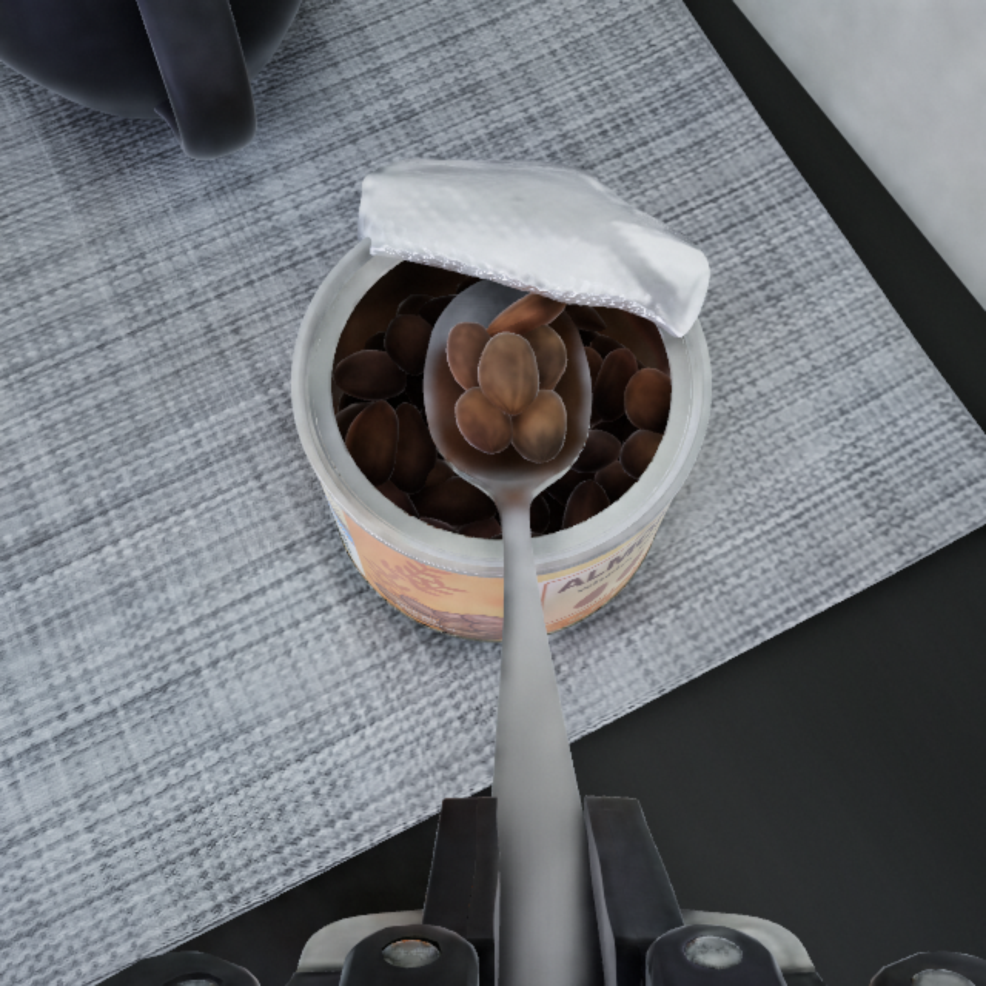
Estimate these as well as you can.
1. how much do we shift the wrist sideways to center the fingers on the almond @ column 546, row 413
right by 0.4 centimeters
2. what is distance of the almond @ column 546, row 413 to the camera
22.1 centimeters
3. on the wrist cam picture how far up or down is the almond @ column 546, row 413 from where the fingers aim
up by 5.6 centimeters
